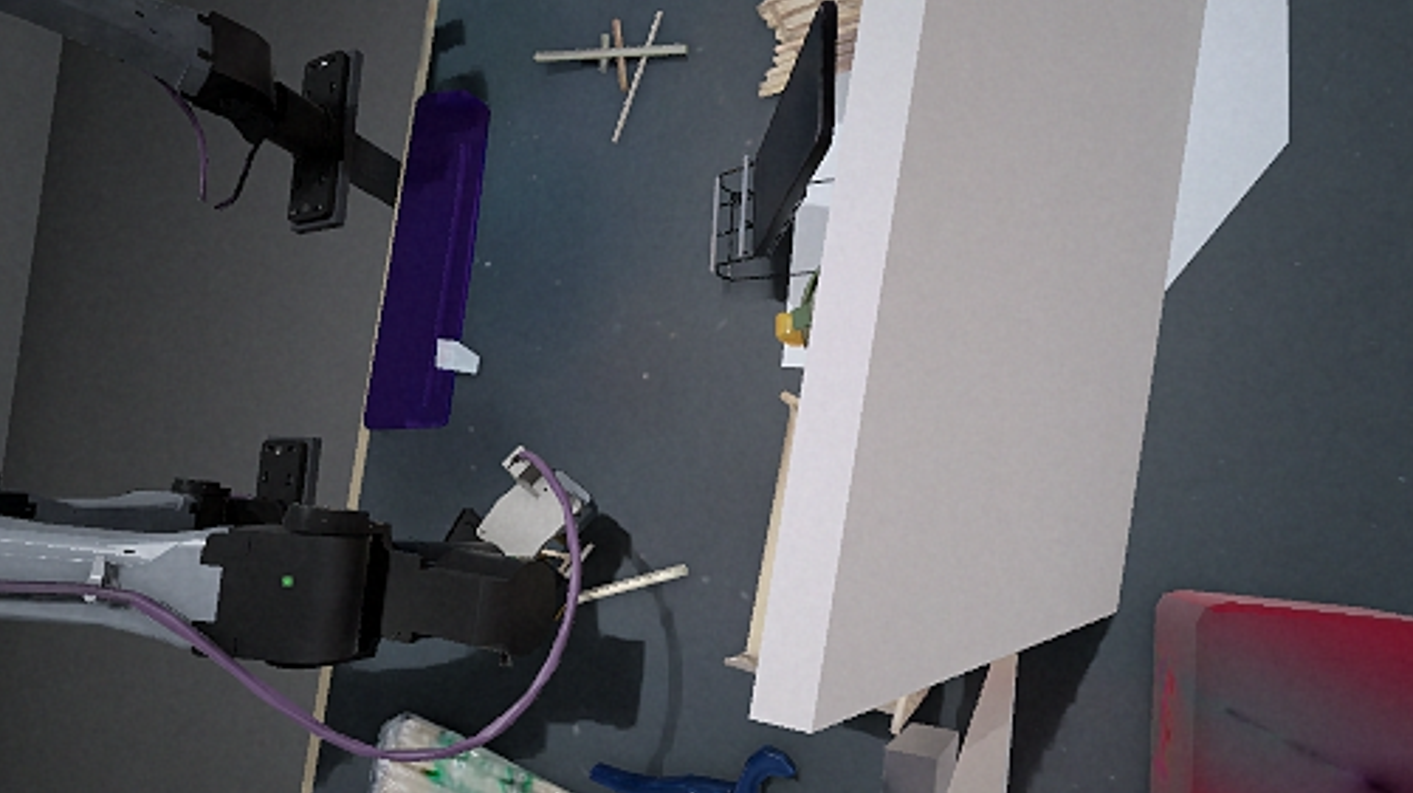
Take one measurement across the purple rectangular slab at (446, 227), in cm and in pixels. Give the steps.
Actual span ≈ 35.6 cm
Edges: (414, 428), (469, 93)
Span in pixels = √((469 - 414)² + (428 - 93)²) = 339 px
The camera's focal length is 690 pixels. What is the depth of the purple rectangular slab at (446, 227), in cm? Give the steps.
Distance from the camera = focal length · actual span / span in pixels = 690 · 35.6 / 339 = 72.5 cm
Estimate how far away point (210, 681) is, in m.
2.02
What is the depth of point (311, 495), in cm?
77.7
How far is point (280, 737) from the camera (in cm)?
185.8
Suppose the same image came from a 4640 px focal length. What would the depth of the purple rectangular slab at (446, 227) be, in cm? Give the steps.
Distance from the camera = focal length · actual span / span in pixels = 4640 · 35.6 / 339 = 487.3 cm
